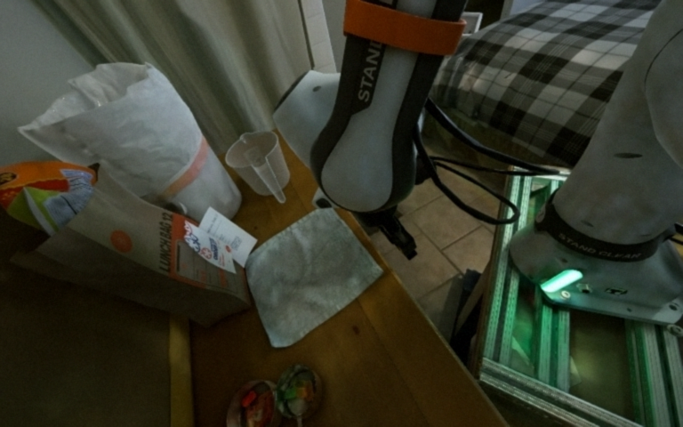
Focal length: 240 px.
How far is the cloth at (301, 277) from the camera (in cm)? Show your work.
True size ~ 23.2 cm
Edges: (258, 309), (355, 237)
Size in the image = sqrt((355 - 258)**2 + (309 - 237)**2) = 121 px
Depth = focal length * true size / size in the image = 240 * 23.2 / 121 = 46.0 cm
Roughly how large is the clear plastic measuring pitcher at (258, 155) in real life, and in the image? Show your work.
True size ~ 16.2 cm
Edges: (240, 138), (287, 183)
Size in the image = sqrt((287 - 240)**2 + (183 - 138)**2) = 65 px
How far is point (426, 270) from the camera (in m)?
1.31
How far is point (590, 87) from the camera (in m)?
0.92
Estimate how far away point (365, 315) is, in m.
0.41
